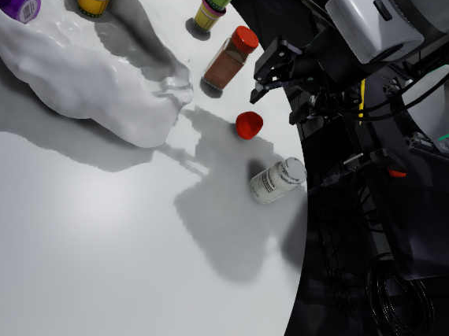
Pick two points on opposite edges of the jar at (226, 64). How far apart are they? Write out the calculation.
Actual size ≈ 5.1 cm
Opposite edges: (214, 55), (237, 73)
Size in pixels = √((237 − 214)² + (73 − 55)²) = 29 px
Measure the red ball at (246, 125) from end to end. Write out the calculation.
Actual size ≈ 4.7 cm
Opposite edges: (237, 134), (258, 114)
Size in pixels = √((258 − 237)² + (134 − 114)²) = 29 px
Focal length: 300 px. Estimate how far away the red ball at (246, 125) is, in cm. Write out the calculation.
Distance = focal length × actual size / size in pixels = 300 × 4.7 / 29 = 48.6 cm
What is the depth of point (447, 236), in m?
0.564
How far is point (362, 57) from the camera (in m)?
0.253
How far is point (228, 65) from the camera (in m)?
0.491
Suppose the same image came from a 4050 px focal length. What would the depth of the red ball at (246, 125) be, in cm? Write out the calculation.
Distance = focal length × actual size / size in pixels = 4050 × 4.7 / 29 = 656.4 cm
